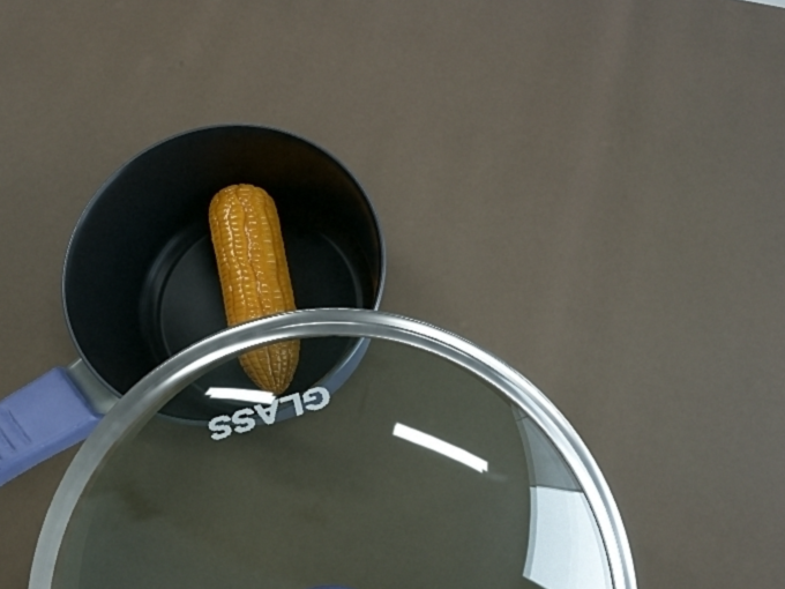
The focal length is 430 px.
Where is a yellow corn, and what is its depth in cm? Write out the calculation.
Location: (243, 265)
Edges: (216, 258), (283, 246)
Size in the image = sqrt((283 - 216)**2 + (258 - 246)**2) = 68 px
Actual size ~ 4.4 cm
Distance = focal length * actual size / size in the image = 430 * 4.4 / 68 = 27.8 cm
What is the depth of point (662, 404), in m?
0.279
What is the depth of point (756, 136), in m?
0.327
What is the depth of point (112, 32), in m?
0.365
